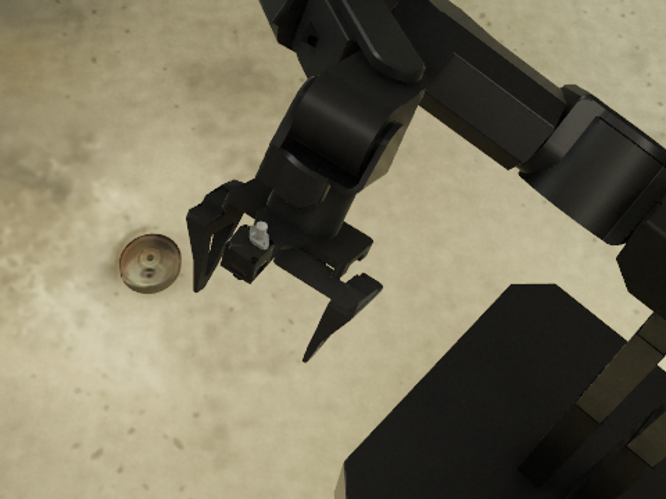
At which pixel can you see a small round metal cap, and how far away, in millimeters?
(140,257), 2221 millimeters

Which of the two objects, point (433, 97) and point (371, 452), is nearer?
point (433, 97)

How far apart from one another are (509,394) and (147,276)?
0.784 metres

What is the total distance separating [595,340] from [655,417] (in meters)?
0.542

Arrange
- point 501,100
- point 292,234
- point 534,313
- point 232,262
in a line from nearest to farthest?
point 232,262, point 292,234, point 501,100, point 534,313

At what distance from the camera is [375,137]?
2.368 ft

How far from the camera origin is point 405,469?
1.869 meters

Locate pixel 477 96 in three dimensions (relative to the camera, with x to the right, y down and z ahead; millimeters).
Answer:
(134, -142, 989)

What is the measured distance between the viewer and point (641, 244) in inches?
39.22

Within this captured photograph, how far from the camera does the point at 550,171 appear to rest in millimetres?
1026

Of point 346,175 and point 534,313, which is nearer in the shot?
point 346,175

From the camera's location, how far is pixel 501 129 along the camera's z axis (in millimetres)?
1002

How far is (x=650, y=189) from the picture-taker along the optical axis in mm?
1015

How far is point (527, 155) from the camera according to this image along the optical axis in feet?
3.318

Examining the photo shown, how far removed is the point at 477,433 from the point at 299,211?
1.242 metres

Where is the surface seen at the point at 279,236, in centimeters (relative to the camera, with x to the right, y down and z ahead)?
(-3.7, -0.9, 73.9)

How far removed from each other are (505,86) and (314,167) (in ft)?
1.018

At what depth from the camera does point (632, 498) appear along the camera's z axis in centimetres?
187.9
